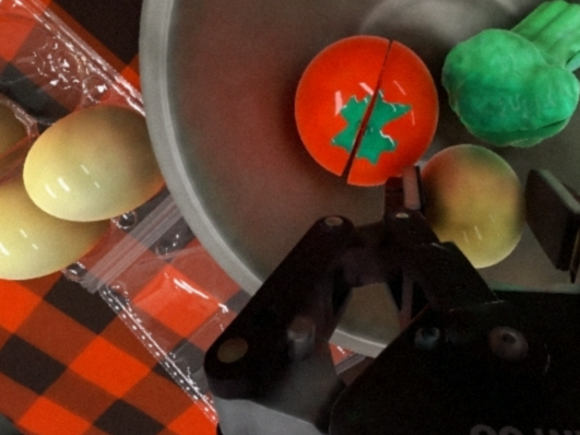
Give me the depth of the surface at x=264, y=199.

17.1 centimeters

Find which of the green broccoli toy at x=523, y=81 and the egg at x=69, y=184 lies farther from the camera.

The egg

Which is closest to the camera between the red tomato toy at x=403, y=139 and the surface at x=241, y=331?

The surface at x=241, y=331

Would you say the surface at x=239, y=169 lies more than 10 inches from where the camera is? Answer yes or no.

No

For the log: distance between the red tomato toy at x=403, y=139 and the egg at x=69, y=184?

12.0 centimeters

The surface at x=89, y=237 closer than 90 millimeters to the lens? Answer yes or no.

No

